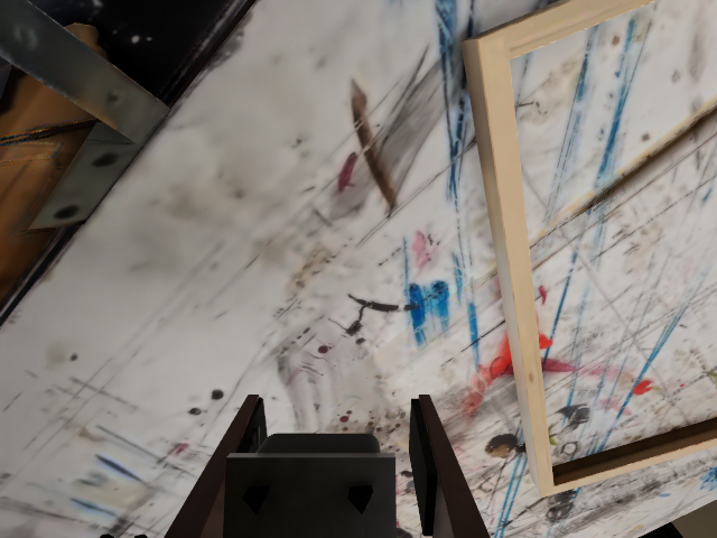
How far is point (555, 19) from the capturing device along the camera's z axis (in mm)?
142

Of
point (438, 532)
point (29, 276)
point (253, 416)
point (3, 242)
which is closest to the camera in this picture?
point (438, 532)

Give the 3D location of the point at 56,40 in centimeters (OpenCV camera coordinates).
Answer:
(-7.8, -5.9, 9.6)

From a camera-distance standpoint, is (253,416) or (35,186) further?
(35,186)

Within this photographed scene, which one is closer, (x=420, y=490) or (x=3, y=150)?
(x=420, y=490)

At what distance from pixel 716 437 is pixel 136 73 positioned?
0.465m

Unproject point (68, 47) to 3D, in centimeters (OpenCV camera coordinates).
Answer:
(-7.8, -6.0, 10.0)

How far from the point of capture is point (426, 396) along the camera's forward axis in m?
0.141

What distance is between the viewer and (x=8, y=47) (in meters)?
0.088

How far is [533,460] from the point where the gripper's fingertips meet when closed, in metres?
0.223

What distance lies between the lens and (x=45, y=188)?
171 mm

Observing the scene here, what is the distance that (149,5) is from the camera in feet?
0.517

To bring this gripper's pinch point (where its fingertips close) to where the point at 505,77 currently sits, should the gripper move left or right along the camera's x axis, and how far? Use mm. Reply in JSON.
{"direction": "right", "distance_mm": 67}

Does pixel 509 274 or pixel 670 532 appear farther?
pixel 670 532

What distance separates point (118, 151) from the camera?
16.1cm

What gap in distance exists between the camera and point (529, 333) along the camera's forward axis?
0.218 m

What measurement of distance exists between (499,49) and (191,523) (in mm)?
185

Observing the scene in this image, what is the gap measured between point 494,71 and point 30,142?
199 mm

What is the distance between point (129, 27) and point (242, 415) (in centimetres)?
17.0

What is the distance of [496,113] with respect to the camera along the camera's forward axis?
156 mm

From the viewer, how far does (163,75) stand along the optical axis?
6.71 inches

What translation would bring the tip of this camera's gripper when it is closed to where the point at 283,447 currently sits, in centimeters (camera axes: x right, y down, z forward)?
(-0.6, -2.9, -7.8)

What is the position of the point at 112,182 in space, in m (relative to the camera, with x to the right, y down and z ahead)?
(-0.111, -0.039, 0.167)

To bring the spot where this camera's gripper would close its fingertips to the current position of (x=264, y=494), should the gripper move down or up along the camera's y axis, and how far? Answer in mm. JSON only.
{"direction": "up", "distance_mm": 27}

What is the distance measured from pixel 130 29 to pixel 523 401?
12.12 inches

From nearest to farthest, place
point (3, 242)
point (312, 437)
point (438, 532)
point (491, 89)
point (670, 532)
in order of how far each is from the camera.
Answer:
point (312, 437), point (438, 532), point (491, 89), point (3, 242), point (670, 532)

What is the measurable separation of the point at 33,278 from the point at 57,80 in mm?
157
